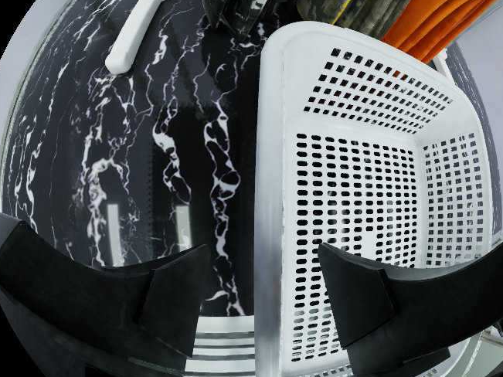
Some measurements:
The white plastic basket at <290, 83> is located 12.2 cm from the end effector's fingertips.
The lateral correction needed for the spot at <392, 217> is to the right.
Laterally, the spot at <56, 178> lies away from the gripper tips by 25.1 cm left.
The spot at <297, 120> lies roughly 13.5 cm from the fingertips.
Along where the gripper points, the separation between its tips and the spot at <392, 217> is 8.1 cm.
